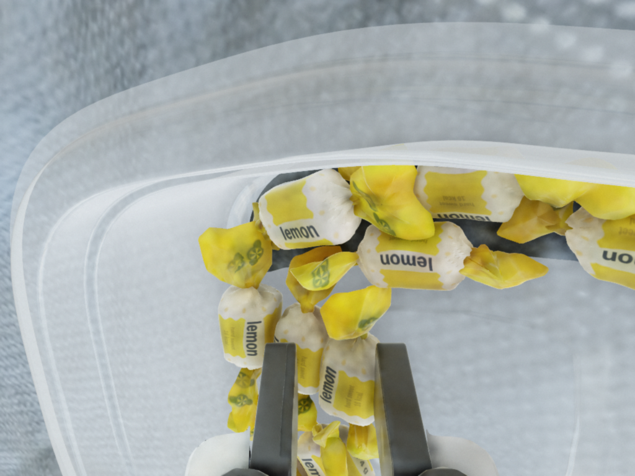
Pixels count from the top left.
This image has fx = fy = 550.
### How far into the scene is the candy near [306, 215], counting from the camera? Answer in a sentence.
The range from the camera to the candy near [306, 215] is 12.0 cm.

### How far would I have to move to get from the sweet near [358, 346] to the candy near [306, 215] in a straight line? Answer in a sentence.
As the crow flies, the sweet near [358, 346] to the candy near [306, 215] is 3.7 cm.

### Where along the depth axis is point [376, 279], counting from the camera? Answer in a sentence.
The range from the camera to point [376, 279] is 12.4 cm.

### What distance separates the sweet near [358, 346] from the camera? Answer in a sentence.
The sweet near [358, 346] appears at a camera distance of 13.5 cm.

### How far are point [309, 253] and point [490, 243] from each other? Answer in a sentence.
From point [309, 253] to point [490, 243] it is 4.3 cm.

### What depth would a depth sensor at the camera report for point [301, 326]? Answer in a sentence.
Relative to the camera, point [301, 326] sits at a depth of 13.9 cm.

